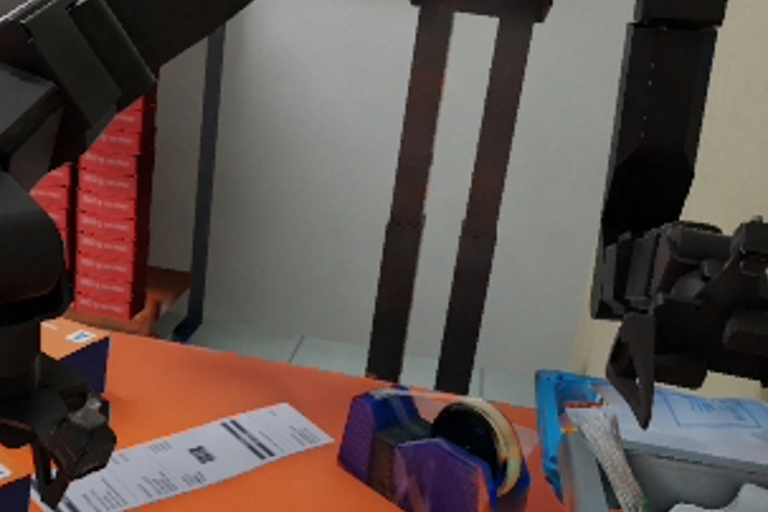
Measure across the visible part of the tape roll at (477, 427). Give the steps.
Actual size: about 7.9 cm
Opposite edges: (443, 406), (519, 470)
Size in pixels = sqrt((519 - 443)^2 + (470 - 406)^2) = 99 px
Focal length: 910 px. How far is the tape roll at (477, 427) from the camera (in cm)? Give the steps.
Distance from the camera = focal length * actual size / size in pixels = 910 * 7.9 / 99 = 72.6 cm
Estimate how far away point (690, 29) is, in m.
0.932
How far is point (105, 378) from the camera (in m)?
0.876
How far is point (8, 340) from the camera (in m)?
0.498
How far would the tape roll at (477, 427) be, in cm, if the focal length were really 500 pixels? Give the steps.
Distance from the camera = focal length * actual size / size in pixels = 500 * 7.9 / 99 = 39.9 cm
